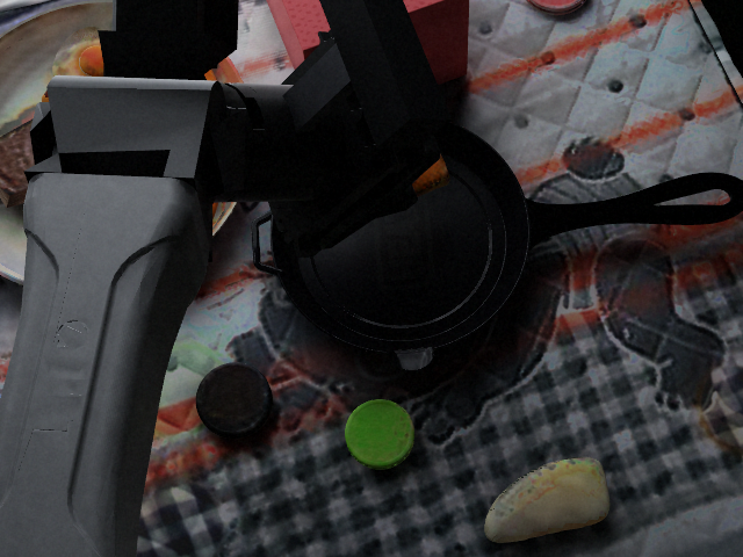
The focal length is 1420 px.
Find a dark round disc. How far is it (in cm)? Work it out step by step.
Position in the image: (228, 390)
Edge pixels: (196, 400), (272, 400)
Apparent span = 272 − 196 = 76 px
Real span ≈ 4.4 cm
Distance from the camera = focal length × real span / apparent span = 1420 × 4.4 / 76 = 82.2 cm
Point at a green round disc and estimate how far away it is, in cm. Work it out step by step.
Position in the image: (386, 431)
Edge pixels: (379, 399), (379, 469)
Apparent span = 469 − 399 = 70 px
Real span ≈ 4.1 cm
Distance from the camera = focal length × real span / apparent span = 1420 × 4.1 / 70 = 83.2 cm
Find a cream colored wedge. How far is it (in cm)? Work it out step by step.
Position in the image: (560, 486)
Edge pixels: (488, 511), (607, 485)
Apparent span = √((607 − 488)² + (511 − 485)²) = 122 px
Real span ≈ 6.7 cm
Distance from the camera = focal length × real span / apparent span = 1420 × 6.7 / 122 = 78.0 cm
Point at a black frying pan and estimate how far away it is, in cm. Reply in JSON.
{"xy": [434, 303], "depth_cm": 82.9}
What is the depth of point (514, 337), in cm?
82.6
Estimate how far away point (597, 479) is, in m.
0.781
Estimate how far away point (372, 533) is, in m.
0.792
